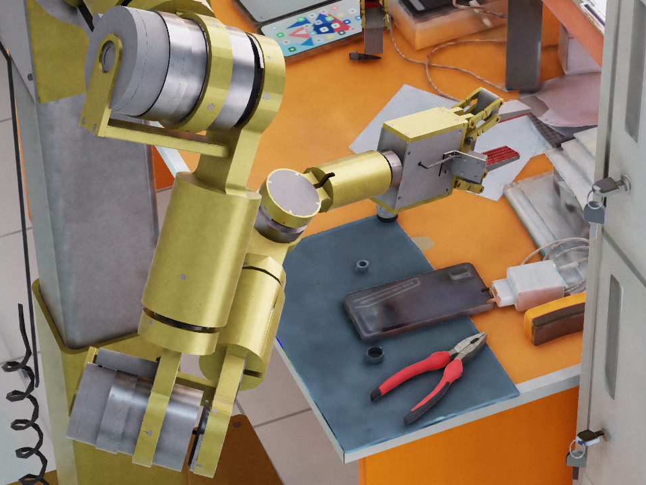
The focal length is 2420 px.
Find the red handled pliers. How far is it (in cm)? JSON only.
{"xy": [475, 342], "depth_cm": 272.1}
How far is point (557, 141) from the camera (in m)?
2.861
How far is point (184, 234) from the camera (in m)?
2.202
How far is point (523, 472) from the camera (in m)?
2.793
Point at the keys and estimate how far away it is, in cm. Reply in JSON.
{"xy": [577, 461], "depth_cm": 266.8}
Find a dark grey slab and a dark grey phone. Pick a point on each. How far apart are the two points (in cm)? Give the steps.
Dark grey slab: pixel (528, 11), depth: about 299.4 cm
Dark grey phone: pixel (384, 317), depth: about 275.9 cm
Offset in the image plane: about 41.3 cm
Depth offset = 299.4 - 275.9 = 23.5 cm
Total distance = sqrt(offset in the image plane^2 + depth offset^2) = sqrt(41.3^2 + 23.5^2) = 47.5 cm
